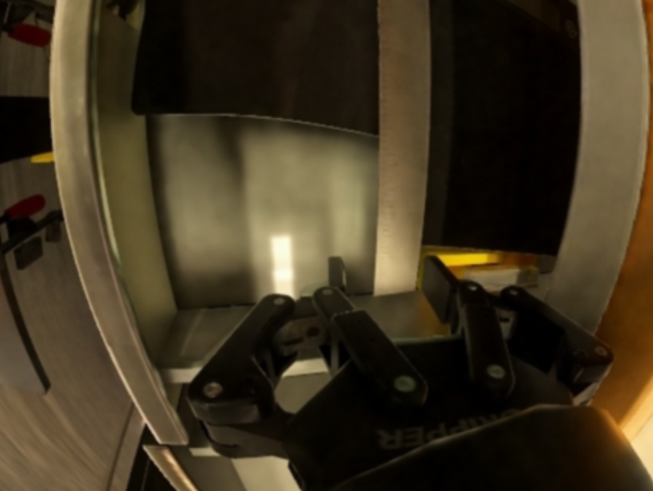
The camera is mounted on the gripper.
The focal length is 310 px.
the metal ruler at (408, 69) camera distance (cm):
12.3
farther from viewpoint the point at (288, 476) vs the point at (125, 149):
point at (288, 476)
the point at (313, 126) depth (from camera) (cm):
15.6
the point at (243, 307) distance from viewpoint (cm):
18.2
